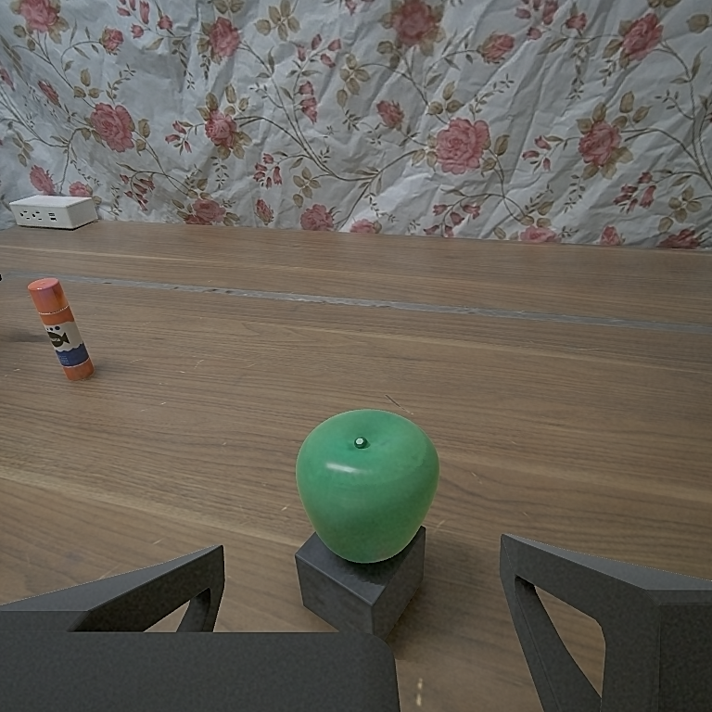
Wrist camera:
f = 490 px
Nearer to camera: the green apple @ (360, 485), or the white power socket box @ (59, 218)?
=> The green apple is closer.
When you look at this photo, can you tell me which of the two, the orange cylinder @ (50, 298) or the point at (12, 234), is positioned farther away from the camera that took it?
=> It's the point at (12, 234).
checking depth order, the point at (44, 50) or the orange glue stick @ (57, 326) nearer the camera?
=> The orange glue stick @ (57, 326) is in front.
